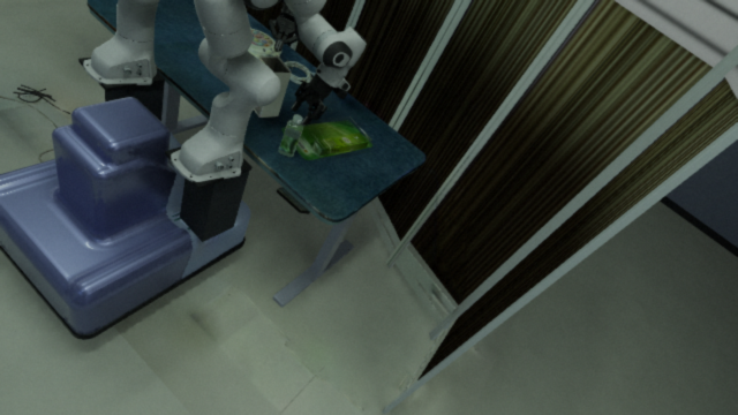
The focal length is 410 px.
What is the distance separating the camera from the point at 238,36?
37.79 inches

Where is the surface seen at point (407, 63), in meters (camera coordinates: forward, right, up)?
(2.053, 0.194, 0.720)

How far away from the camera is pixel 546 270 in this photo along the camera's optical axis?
3.911ft

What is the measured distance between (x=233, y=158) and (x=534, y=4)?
48.27 inches

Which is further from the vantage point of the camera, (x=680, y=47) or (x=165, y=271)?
(x=165, y=271)

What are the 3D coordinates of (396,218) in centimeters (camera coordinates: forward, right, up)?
(229.4, 15.2, -6.1)

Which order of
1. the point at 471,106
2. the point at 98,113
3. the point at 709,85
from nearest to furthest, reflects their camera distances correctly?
the point at 709,85 → the point at 98,113 → the point at 471,106

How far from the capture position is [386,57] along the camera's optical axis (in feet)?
6.963

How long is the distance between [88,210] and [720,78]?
1.889m

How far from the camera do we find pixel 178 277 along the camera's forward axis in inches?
62.28

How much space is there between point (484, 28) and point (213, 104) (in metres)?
1.170

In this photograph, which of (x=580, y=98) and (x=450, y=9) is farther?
(x=450, y=9)

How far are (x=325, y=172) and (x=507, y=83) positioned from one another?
2.647 feet

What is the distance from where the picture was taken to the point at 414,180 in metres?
2.145

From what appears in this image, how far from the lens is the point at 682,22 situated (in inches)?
45.47

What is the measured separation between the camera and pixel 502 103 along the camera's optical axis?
165.2cm

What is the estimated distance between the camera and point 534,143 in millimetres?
1554
